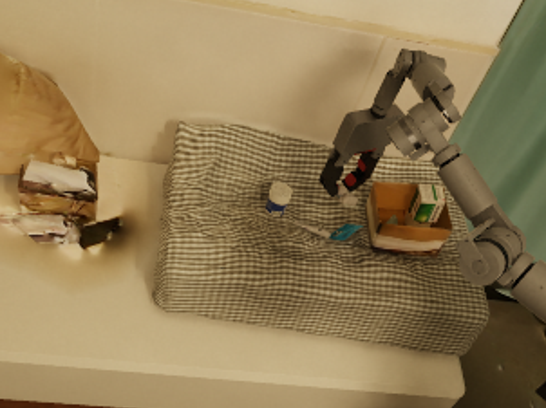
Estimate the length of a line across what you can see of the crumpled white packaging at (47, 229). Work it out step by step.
True size ≈ 17.7 cm
Edge pixels: (18, 226), (80, 234)
Size in pixels = sqrt((80 - 18)^2 + (234 - 226)^2) = 63 px
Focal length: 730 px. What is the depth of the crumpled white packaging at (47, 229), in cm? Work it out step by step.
Distance = focal length * true size / size in pixels = 730 * 17.7 / 63 = 205.1 cm
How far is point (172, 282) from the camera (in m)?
1.94
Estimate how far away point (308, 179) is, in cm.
224.9
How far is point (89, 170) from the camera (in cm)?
214.6
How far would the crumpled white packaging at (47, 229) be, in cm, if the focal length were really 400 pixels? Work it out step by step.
Distance = focal length * true size / size in pixels = 400 * 17.7 / 63 = 112.4 cm
